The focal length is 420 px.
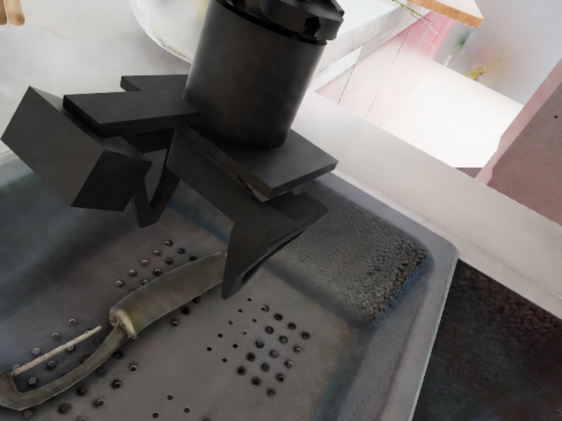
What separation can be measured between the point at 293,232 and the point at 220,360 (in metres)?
0.116

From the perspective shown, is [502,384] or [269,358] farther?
[502,384]

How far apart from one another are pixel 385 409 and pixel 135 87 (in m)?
0.194

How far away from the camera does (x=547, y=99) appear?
24.64 inches

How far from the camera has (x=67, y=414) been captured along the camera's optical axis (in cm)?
22.5

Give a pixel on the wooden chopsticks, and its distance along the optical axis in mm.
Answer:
(13, 12), 191 mm

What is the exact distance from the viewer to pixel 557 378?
289mm

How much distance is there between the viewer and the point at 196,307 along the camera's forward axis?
0.294 meters

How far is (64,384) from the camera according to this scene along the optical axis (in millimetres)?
225

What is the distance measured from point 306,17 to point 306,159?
7.1 centimetres

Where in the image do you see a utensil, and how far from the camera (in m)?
[170,296], 0.273 m

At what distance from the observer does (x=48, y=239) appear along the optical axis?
0.867 ft

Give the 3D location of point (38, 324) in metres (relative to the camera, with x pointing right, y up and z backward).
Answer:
(-0.149, -0.070, -0.254)

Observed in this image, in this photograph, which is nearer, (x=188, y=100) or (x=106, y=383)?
(x=188, y=100)

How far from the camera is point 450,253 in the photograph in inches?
11.06

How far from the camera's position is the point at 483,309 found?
29.0 centimetres

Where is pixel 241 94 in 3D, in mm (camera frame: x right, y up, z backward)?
(-18, 51, -182)

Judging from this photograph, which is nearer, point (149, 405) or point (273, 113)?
point (273, 113)

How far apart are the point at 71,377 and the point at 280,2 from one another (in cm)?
21.7
